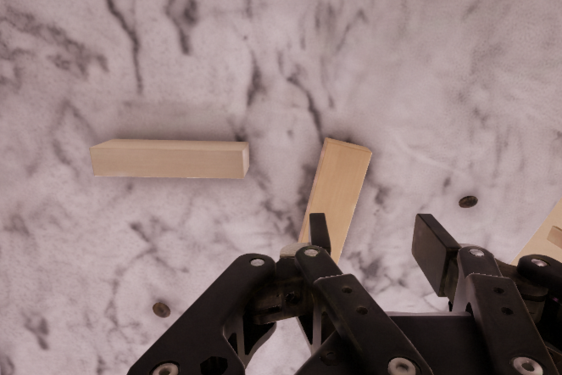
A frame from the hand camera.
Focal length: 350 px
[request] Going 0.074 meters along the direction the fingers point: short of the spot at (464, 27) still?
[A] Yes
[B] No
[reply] [B]
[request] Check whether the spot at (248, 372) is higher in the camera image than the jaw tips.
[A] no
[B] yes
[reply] [A]
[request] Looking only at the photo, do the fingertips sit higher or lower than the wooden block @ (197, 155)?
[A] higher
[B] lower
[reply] [B]
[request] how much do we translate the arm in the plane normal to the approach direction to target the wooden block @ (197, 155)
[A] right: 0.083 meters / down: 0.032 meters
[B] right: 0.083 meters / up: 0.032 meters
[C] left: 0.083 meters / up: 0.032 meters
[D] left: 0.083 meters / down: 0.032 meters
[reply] [C]
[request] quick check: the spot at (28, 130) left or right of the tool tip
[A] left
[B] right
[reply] [A]
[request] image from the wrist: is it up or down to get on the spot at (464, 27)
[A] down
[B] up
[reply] [B]
